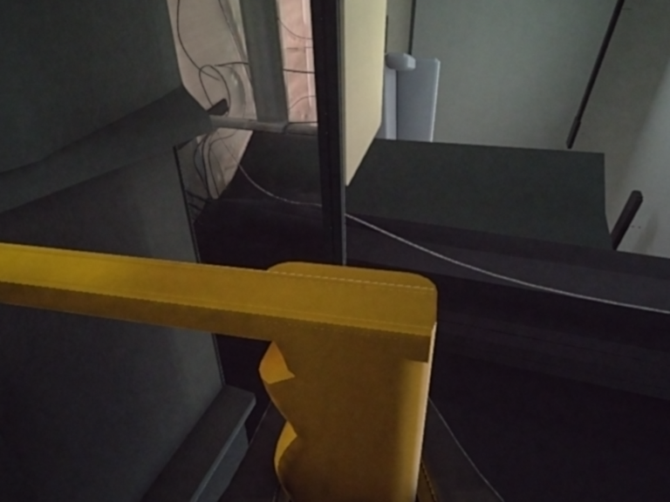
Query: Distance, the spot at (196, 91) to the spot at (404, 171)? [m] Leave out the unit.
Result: 0.98
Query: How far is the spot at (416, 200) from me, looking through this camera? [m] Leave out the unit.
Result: 1.86
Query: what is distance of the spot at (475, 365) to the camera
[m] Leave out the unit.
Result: 1.31
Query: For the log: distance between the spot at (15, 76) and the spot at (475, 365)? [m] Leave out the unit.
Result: 1.39
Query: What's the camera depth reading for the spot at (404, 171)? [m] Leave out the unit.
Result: 1.95
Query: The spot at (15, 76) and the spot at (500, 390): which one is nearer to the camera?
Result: spot at (15, 76)
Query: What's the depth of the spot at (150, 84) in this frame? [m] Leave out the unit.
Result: 0.11
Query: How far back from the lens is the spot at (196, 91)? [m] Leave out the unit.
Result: 1.72
